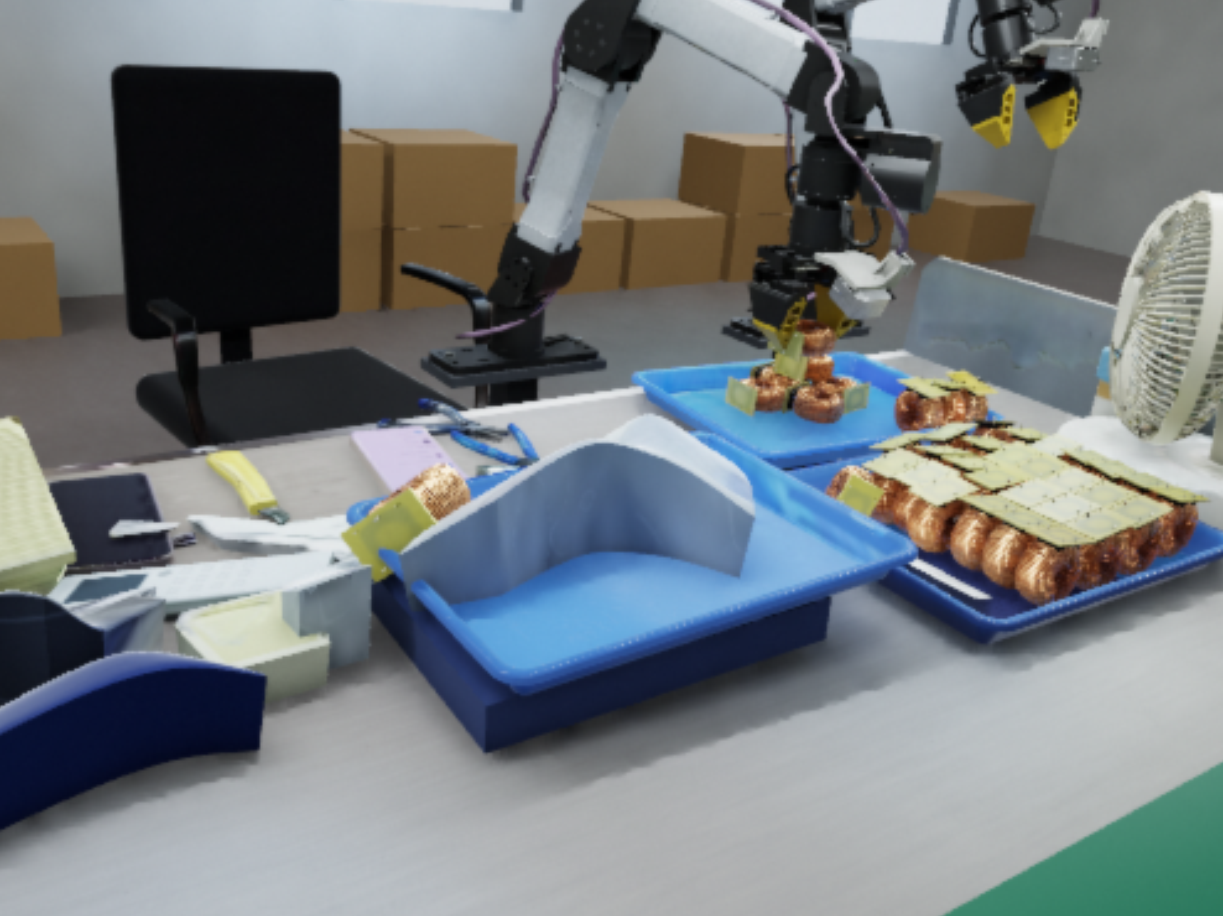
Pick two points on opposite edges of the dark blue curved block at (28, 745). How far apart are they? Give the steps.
Actual span ≈ 5.7 cm
Edges: (12, 700), (51, 806)
Span in pixels = √((51 - 12)² + (806 - 700)²) = 113 px
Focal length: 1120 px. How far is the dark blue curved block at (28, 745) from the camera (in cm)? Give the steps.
Distance from the camera = focal length · actual span / span in pixels = 1120 · 5.7 / 113 = 56.5 cm
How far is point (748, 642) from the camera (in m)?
0.72
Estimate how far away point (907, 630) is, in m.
0.81
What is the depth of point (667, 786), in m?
0.63
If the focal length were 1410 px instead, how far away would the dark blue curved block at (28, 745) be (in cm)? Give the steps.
Distance from the camera = focal length · actual span / span in pixels = 1410 · 5.7 / 113 = 71.1 cm
